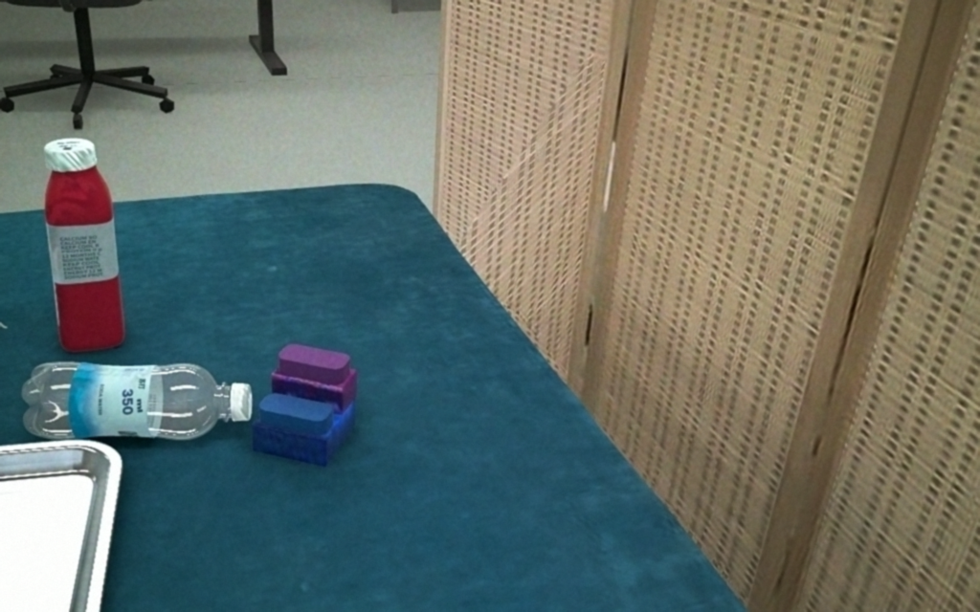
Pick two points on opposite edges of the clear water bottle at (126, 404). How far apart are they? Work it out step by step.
Physical size ≈ 5.4 cm
Edges: (126, 366), (126, 435)
Size in pixels = 435 − 366 = 69 px
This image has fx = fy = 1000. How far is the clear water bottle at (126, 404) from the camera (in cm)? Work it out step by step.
Distance from the camera = focal length × physical size / size in pixels = 1000 × 5.4 / 69 = 78.3 cm
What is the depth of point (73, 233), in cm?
84.9
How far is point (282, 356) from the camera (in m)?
0.80
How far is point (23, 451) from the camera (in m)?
0.75
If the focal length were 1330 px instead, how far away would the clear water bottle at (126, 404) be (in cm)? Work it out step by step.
Distance from the camera = focal length × physical size / size in pixels = 1330 × 5.4 / 69 = 104.1 cm
